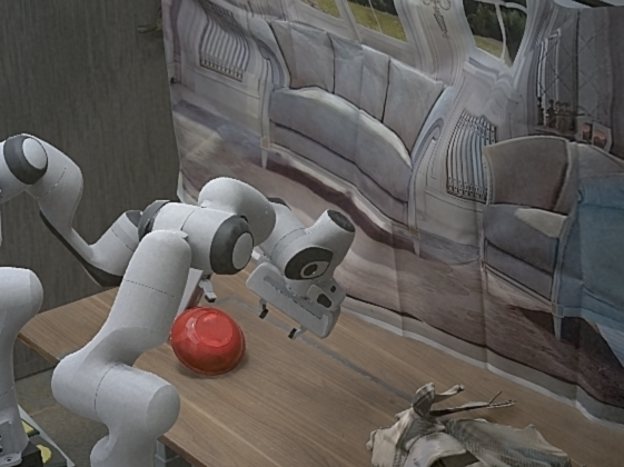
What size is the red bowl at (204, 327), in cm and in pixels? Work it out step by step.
Real size ~ 16.0 cm
Opposite edges: (170, 341), (244, 341)
Apparent size = 244 - 170 = 74 px
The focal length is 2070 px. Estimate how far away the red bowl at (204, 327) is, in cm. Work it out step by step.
Distance from the camera = focal length * real size / apparent size = 2070 * 16.0 / 74 = 447.6 cm
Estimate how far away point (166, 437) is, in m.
4.203
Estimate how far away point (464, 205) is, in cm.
418.9
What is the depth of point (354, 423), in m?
4.218
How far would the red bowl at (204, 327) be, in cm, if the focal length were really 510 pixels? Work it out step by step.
Distance from the camera = focal length * real size / apparent size = 510 * 16.0 / 74 = 110.3 cm
